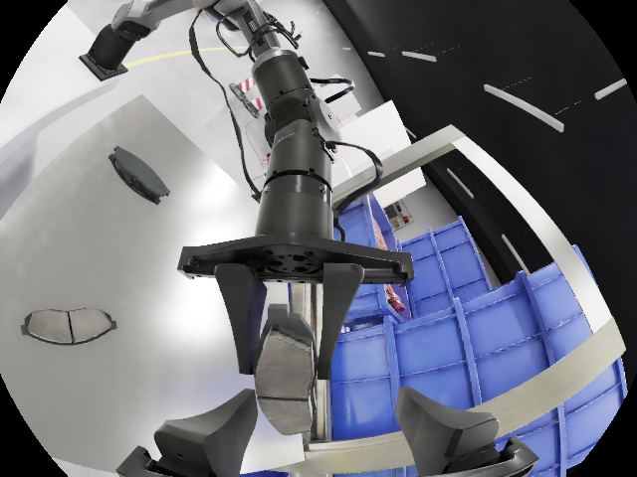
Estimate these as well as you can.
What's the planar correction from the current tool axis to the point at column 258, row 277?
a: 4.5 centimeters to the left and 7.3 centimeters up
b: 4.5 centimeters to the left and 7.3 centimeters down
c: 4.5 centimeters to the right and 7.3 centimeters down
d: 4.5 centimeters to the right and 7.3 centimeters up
a
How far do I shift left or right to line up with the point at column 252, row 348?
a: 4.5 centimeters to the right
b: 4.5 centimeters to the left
b
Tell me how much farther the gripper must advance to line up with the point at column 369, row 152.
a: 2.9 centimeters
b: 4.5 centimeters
a
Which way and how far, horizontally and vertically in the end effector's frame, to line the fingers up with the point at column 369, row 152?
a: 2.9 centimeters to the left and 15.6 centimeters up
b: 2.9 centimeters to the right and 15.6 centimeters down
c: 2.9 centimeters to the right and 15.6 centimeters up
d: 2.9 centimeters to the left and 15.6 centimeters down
c
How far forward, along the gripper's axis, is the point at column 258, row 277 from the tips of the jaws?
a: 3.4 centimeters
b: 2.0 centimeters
a
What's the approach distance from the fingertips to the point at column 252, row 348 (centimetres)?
1.1 centimeters.
